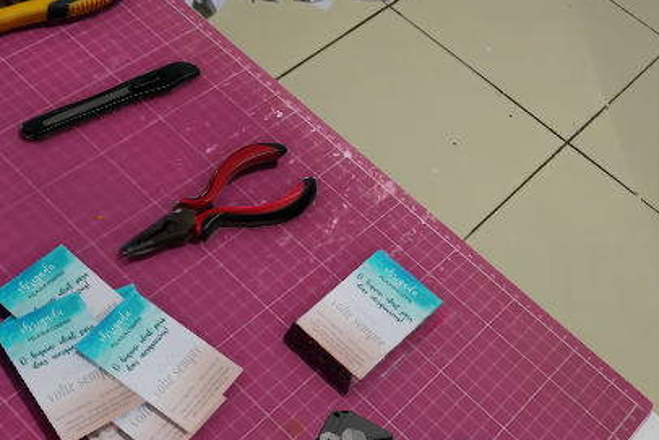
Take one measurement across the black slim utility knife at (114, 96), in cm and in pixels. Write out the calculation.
Physical size ≈ 13.0 cm
Opposite edges: (22, 131), (197, 66)
Size in pixels = √((197 - 22)² + (131 - 66)²) = 187 px
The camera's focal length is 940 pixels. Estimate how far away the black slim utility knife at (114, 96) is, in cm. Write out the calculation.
Distance from the camera = focal length × physical size / size in pixels = 940 × 13.0 / 187 = 65.3 cm
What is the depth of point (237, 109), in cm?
65.3
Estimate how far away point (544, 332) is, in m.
0.606
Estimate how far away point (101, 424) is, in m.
0.495
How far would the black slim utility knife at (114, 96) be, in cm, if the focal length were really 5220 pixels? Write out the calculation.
Distance from the camera = focal length × physical size / size in pixels = 5220 × 13.0 / 187 = 362.9 cm
